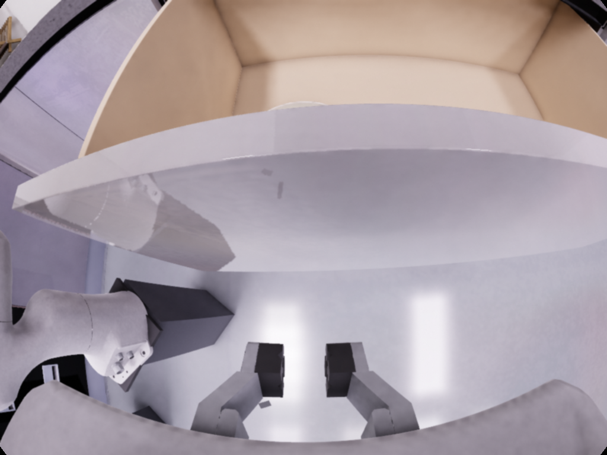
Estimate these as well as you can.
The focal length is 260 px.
[request] I'd like the distance from the camera to pixel (x=257, y=394).
[reply] 8.2 centimeters
[request] Depth difference? pixel (x=26, y=224) vs. pixel (x=431, y=29).
[reply] 17.9 centimeters
[request] So how far is pixel (x=271, y=202) from pixel (x=117, y=192)?
[reply] 6.9 centimeters
[request] How far off is pixel (x=287, y=281) from whoever took this picture?
[reply] 83.7 centimeters
[request] Give me the difference in range between pixel (x=272, y=412) and pixel (x=271, y=202), the first being farther.
[reply] 60.9 centimeters
[request] Checking: how far is pixel (x=117, y=192) from my camera right now?
[reply] 9.0 centimeters
